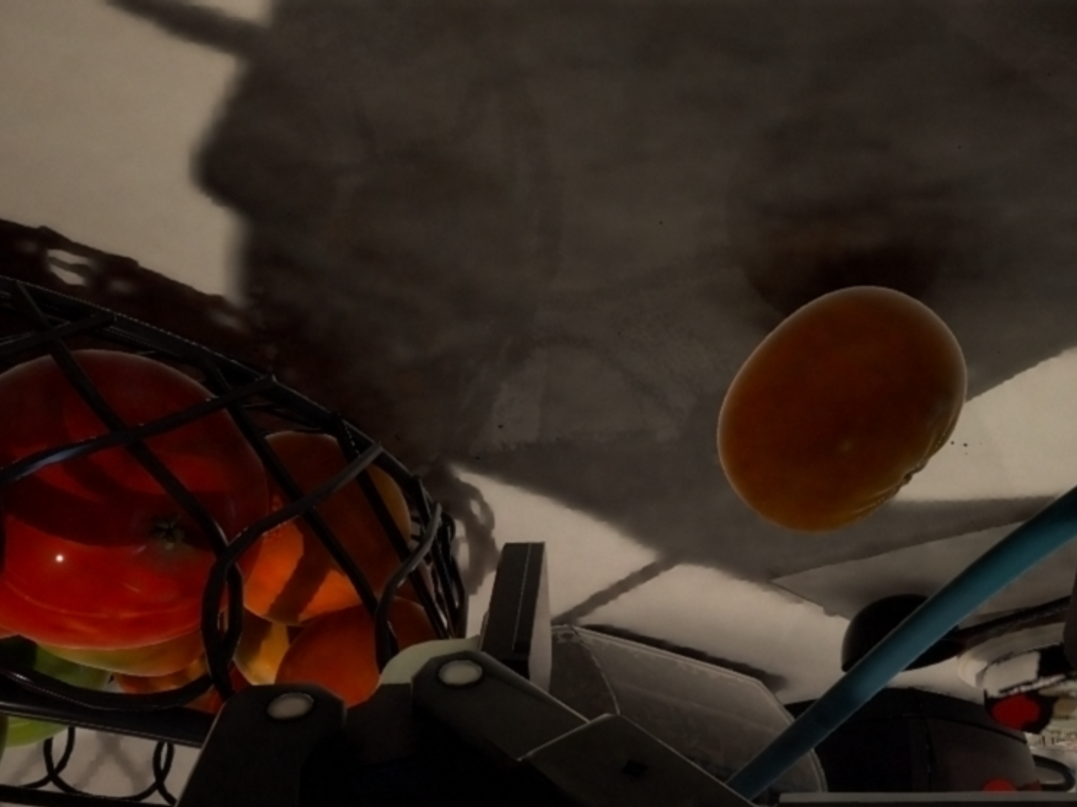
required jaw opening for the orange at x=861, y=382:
0.052 meters.
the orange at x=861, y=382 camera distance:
0.184 meters.
